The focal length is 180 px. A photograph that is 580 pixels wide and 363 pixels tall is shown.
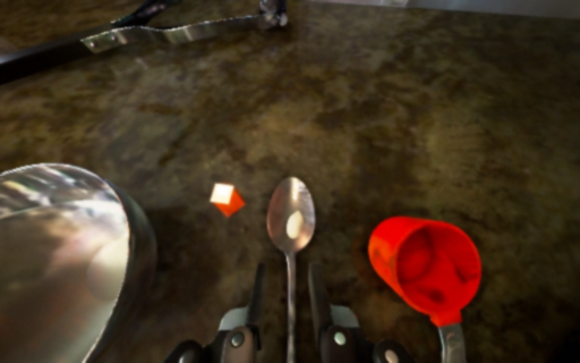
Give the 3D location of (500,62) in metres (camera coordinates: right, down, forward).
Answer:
(0.248, -0.140, 0.209)

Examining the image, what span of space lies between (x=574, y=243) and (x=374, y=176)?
16.0 centimetres

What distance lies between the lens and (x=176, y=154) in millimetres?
175

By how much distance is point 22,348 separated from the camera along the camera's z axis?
0.344 ft

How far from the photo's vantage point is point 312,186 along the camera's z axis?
0.529 ft

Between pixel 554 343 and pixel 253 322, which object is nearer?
pixel 253 322

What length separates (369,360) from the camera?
0.234ft

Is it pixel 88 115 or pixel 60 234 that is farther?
pixel 88 115

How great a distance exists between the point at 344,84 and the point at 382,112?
0.054 meters

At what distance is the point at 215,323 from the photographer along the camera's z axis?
127mm

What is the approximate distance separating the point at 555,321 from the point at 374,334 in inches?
5.02

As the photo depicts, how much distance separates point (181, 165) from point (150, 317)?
0.401 feet

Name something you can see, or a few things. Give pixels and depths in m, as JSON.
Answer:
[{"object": "measuring cup", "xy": [435, 270], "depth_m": 0.127}, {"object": "silver spoon", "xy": [298, 194], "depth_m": 0.148}]

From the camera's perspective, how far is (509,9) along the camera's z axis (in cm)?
48.7

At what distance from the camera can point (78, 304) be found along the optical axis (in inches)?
5.05

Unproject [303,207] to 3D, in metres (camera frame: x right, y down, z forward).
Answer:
(0.011, 0.021, 0.148)

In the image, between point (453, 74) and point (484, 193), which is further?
point (453, 74)

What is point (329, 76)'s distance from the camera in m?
0.207
